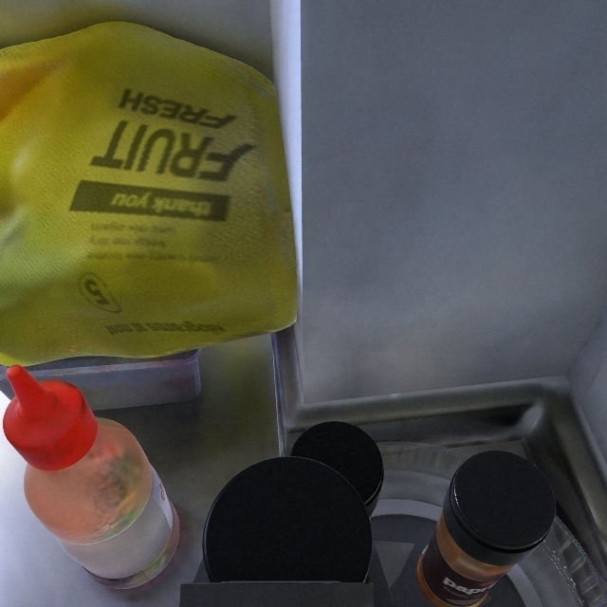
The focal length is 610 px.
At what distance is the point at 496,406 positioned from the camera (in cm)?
36.5

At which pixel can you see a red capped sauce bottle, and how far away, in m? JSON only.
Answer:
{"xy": [115, 513], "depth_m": 0.269}

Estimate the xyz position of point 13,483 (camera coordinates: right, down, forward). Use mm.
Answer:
(-181, 112, 378)

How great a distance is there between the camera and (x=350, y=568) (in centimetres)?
14.1

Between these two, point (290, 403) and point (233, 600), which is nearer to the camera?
point (233, 600)

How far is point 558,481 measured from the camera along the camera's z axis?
13.93 inches

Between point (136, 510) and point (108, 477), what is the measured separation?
0.030m

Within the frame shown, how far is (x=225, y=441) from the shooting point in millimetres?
395

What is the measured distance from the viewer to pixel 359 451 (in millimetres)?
254

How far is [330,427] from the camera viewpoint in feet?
0.858

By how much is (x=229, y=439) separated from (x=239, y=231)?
0.165 metres

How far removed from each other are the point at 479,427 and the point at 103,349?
0.229 m

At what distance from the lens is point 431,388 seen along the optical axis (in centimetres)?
37.0

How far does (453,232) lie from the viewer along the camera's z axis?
10.44 inches

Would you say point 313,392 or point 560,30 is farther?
point 313,392

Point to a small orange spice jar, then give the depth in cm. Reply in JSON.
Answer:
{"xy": [517, 494], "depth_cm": 24.0}

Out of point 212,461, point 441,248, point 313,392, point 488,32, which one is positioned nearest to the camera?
point 488,32

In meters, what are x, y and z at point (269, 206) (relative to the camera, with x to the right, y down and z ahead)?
(-0.016, -0.047, 0.295)

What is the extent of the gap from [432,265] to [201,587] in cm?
21.7
